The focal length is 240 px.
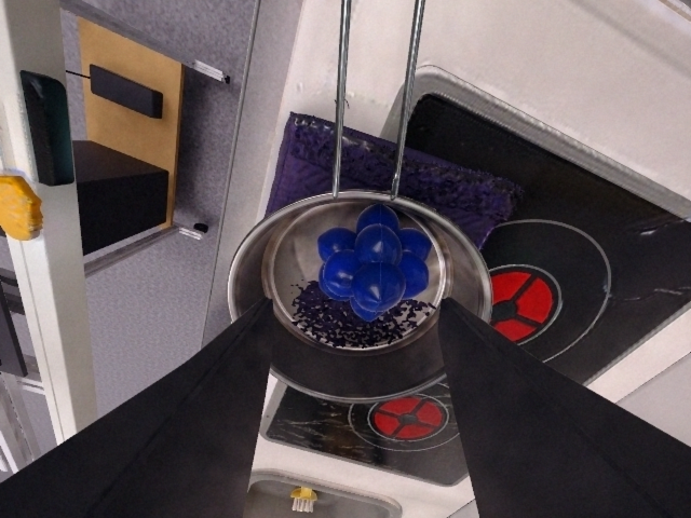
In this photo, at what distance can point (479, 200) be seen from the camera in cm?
9.6

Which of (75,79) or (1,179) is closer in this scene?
(1,179)

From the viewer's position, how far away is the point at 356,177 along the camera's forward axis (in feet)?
0.31

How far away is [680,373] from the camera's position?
0.15 metres

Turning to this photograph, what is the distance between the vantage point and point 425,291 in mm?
116

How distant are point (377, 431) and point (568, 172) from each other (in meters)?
0.21

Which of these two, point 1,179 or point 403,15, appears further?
point 1,179

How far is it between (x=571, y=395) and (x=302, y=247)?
0.10 metres

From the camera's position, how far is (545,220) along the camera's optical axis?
11.4cm

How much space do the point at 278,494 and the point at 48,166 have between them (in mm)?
514

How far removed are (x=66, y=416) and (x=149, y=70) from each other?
0.71 m

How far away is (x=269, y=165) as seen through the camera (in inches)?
4.43

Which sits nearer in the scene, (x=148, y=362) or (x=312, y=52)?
(x=312, y=52)

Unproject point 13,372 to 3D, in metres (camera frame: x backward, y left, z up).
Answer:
(-0.179, 0.250, -0.086)

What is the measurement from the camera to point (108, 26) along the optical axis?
0.37m

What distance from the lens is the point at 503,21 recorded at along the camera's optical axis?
87mm

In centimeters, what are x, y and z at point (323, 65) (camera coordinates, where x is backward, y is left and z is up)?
(-9.5, 0.9, 7.7)
